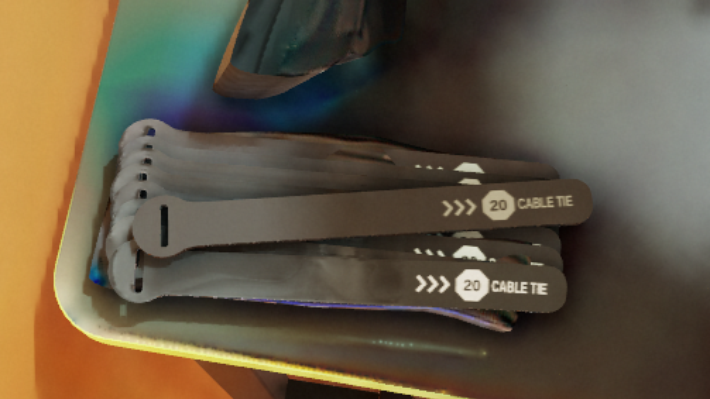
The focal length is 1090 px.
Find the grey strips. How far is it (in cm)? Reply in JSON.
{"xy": [450, 278], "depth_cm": 47.4}
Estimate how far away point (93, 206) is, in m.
0.52
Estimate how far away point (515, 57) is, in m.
0.52
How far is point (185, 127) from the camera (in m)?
0.53
